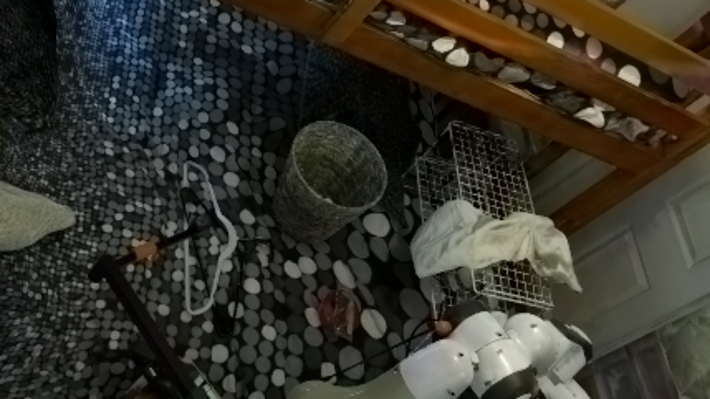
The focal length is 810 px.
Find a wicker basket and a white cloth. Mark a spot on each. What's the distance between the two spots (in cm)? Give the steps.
Wicker basket: at (311, 204), depth ≈ 210.4 cm
White cloth: at (548, 252), depth ≈ 213.8 cm
Offset in the image plane ≈ 63.6 cm
Depth offset = 213.8 - 210.4 = 3.4 cm
Distance = sqrt(offset in the image plane^2 + depth offset^2) = sqrt(63.6^2 + 3.4^2) = 63.7 cm
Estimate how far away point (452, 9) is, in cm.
174.4
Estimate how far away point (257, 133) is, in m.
2.432
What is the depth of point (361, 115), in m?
2.546
